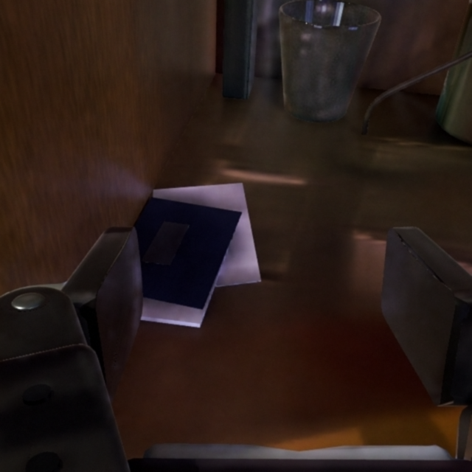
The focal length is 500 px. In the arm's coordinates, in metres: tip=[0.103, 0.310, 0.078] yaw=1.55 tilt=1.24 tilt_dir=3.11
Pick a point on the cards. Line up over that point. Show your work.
Cards: pixel (180, 268)
Where the gripper would land: (242, 452)
Error right in the image ≈ -0.031 m
Error up in the image ≈ 0.092 m
Image right, in the arm's axes = (cos(yaw), sin(yaw)) = (cos(1.55), sin(1.55)) = (0.021, 1.000)
Image up, in the arm's axes = (-sin(yaw), cos(yaw)) = (-1.000, 0.021)
Move = error right × image right + error up × image up = -0.031 × (0.021, 1.000) + 0.092 × (-1.000, 0.021) = (-0.093, -0.029) m
Goal = tip + move = (0.103, 0.310) + (-0.093, -0.029) = (0.010, 0.281) m
Length of the move = √((-0.093)² + (-0.029)²) = 0.097 m
Lined up to begin with (within 0.02 m)? 0.097 ≥ 0.02, so no
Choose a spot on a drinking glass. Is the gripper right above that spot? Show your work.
Drinking glass: pixel (318, 42)
Where the gripper would land: (242, 452)
Error right in the image ≈ 0.051 m
Error up in the image ≈ 0.260 m
Image right, in the arm's axes = (cos(yaw), sin(yaw)) = (cos(1.55), sin(1.55)) = (0.021, 1.000)
Image up, in the arm's axes = (-sin(yaw), cos(yaw)) = (-1.000, 0.021)
Move = error right × image right + error up × image up = 0.051 × (0.021, 1.000) + 0.260 × (-1.000, 0.021) = (-0.259, 0.056) m
Goal = tip + move = (0.103, 0.310) + (-0.259, 0.056) = (-0.156, 0.366) m
Length of the move = √((-0.259)² + 0.056²) = 0.265 m
Lined up (within 0.02 m)? 0.265 ≥ 0.02, so no
